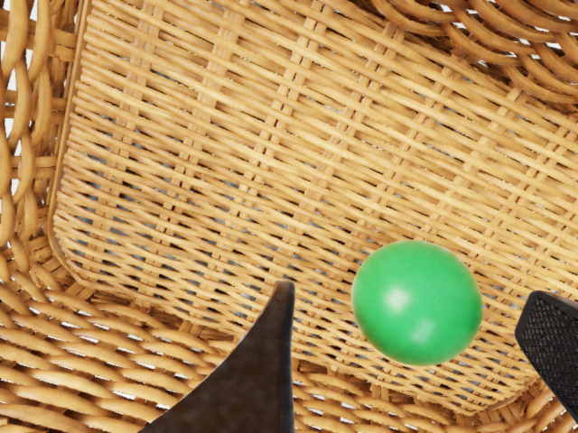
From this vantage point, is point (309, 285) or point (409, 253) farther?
point (309, 285)

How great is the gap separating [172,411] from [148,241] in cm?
9.6

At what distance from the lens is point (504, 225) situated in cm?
13.2

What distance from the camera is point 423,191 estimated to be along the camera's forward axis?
4.98 inches

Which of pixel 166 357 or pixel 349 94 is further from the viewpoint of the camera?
pixel 166 357

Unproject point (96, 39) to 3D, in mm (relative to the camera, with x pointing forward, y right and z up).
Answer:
(107, -63, 58)

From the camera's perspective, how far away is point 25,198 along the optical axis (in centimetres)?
12.1

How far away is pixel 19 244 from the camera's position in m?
0.126

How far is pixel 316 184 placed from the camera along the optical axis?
12.5 cm

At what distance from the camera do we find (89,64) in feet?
0.365

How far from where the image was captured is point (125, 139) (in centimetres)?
12.0

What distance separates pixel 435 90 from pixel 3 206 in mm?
156

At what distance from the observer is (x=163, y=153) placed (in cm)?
12.0

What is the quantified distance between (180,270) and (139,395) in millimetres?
48

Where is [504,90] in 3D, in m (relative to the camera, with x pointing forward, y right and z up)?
(0.114, 0.075, 0.044)

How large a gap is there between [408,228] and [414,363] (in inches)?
1.99

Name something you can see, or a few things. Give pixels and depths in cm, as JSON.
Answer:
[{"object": "green ball", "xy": [429, 298], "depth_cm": 9.5}]
